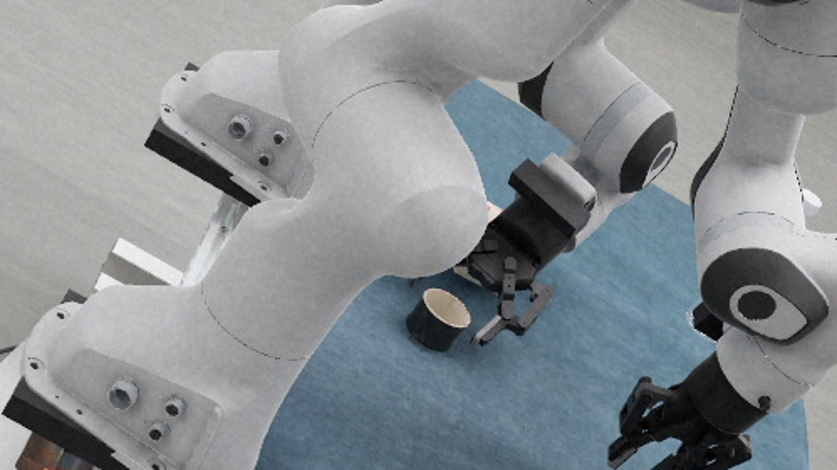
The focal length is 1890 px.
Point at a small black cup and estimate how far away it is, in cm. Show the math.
Location: (440, 326)
Edge pixels: (416, 304), (459, 336)
Apparent size = √((459 - 416)² + (336 - 304)²) = 54 px
Physical size ≈ 5.6 cm
Depth = focal length × physical size / apparent size = 1890 × 5.6 / 54 = 196.0 cm
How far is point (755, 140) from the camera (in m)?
1.649
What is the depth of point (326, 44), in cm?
144.7
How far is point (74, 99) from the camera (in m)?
3.431
